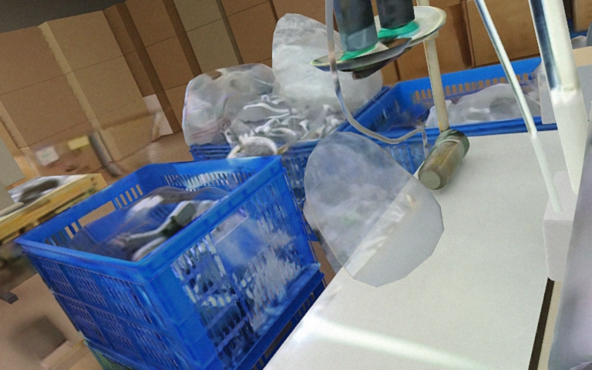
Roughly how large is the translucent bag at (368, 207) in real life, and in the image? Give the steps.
Real size ≈ 17.1 cm
Edge pixels: (316, 145), (417, 266)
Size in pixels = √((417 − 316)² + (266 − 145)²) = 158 px
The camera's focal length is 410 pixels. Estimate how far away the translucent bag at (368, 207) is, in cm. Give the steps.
Depth = focal length × real size / size in pixels = 410 × 17.1 / 158 = 44.4 cm
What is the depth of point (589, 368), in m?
0.064
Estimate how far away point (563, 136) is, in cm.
20.8
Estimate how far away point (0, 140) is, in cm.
124.6
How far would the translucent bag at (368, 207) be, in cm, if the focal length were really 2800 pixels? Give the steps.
Depth = focal length × real size / size in pixels = 2800 × 17.1 / 158 = 303.0 cm
